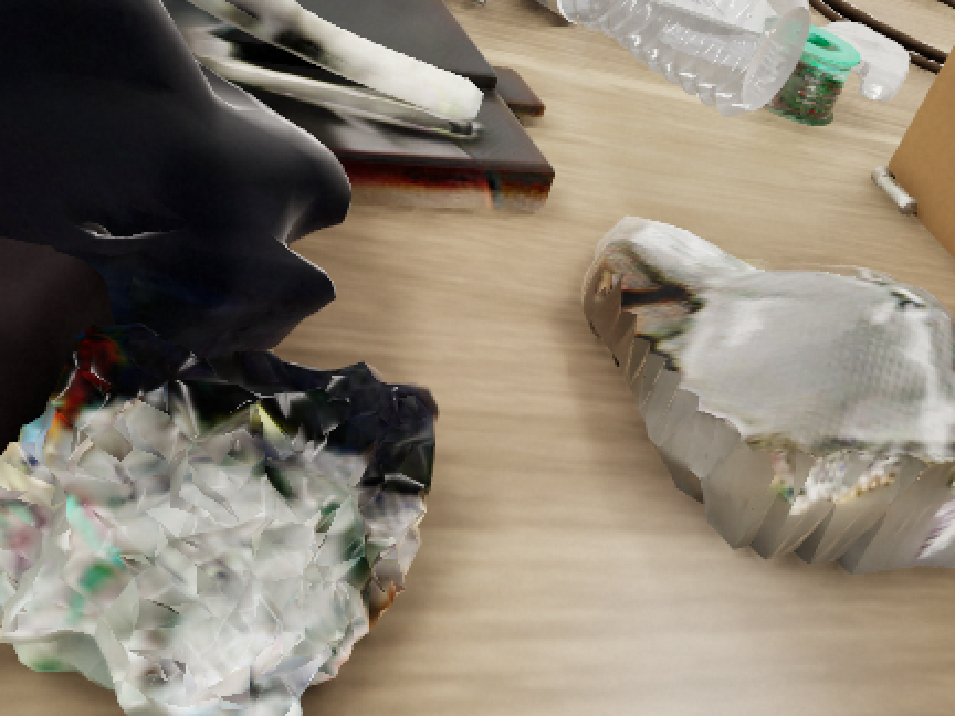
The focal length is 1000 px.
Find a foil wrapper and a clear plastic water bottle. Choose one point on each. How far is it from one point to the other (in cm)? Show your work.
Foil wrapper: at (140, 582), depth ≈ 16.0 cm
Clear plastic water bottle: at (715, 20), depth ≈ 41.1 cm
Offset across the image ≈ 23.0 cm
Depth offset = 41.1 − 16.0 = 25.1 cm
Straight-line distance = √(offset across the image² + depth offset²) = √(23.0² + 25.1²) = 34.0 cm
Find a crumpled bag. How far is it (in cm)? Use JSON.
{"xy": [781, 445], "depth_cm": 22.3}
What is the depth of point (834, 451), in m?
0.222
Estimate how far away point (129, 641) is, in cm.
15.8
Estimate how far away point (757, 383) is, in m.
0.240
